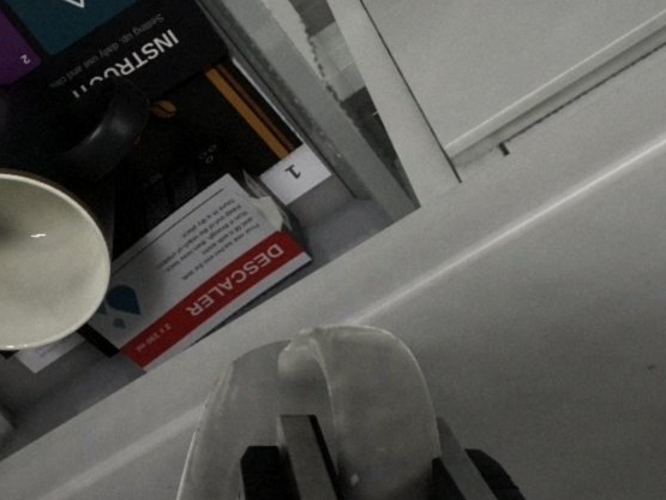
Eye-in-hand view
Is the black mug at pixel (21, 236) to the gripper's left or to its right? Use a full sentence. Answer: With the gripper as reference, the black mug at pixel (21, 236) sits to the left.
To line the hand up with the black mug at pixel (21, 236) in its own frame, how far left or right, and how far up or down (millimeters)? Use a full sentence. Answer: In the gripper frame, pointing the fingers straight at the black mug at pixel (21, 236) calls for a shift of 109 mm to the left and 32 mm down.
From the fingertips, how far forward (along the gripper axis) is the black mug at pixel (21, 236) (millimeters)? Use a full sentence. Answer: Only counting the approach direction, the black mug at pixel (21, 236) is forward of the fingertip plane by 321 mm.
